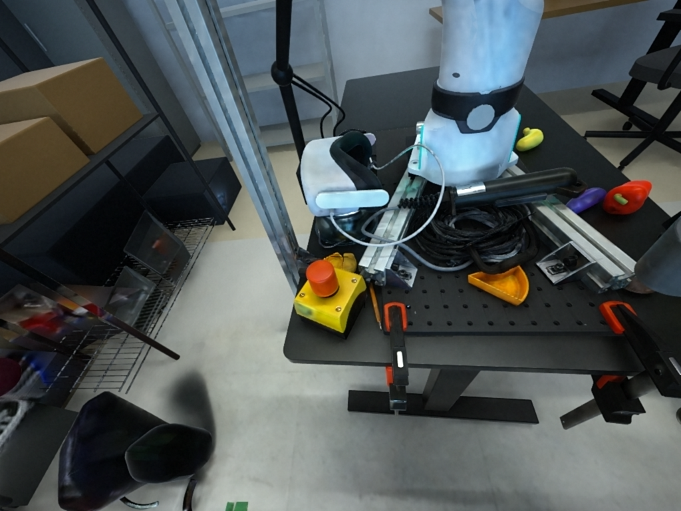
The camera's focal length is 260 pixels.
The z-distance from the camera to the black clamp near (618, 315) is 31.3cm.
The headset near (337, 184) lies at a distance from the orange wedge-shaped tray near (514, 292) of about 29.3cm.
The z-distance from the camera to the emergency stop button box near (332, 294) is 34.7cm.
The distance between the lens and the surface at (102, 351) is 125.9cm.
